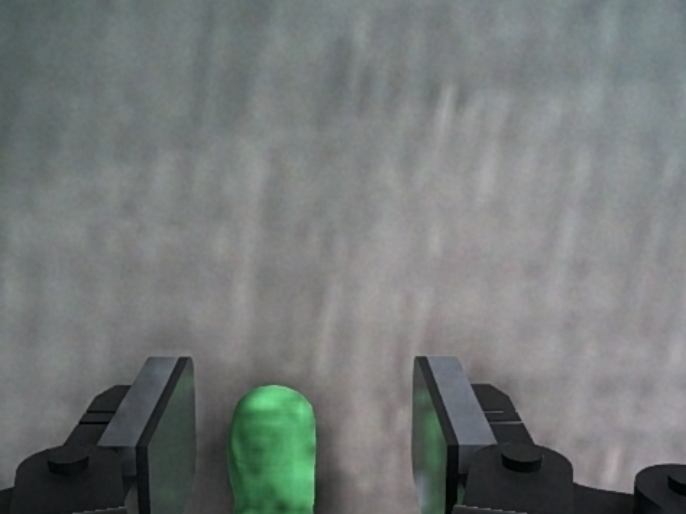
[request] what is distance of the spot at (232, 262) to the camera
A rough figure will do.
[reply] The camera depth at the spot at (232, 262) is 16 cm.
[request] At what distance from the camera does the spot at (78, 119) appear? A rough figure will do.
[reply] From where the picture was taken, the spot at (78, 119) is about 16 cm away.
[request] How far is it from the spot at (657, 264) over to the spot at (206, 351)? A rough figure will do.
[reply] In the real scene, the spot at (657, 264) and the spot at (206, 351) are separated by 8 cm, point to point.
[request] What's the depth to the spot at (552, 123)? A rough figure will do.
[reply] The range from the camera to the spot at (552, 123) is 16 cm.
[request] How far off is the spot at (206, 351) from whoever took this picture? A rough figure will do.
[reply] The distance between the lens and the spot at (206, 351) is 17 cm.
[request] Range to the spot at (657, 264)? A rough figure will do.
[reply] The camera depth at the spot at (657, 264) is 16 cm.
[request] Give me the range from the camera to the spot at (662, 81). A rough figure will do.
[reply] The spot at (662, 81) appears at a camera distance of 16 cm.
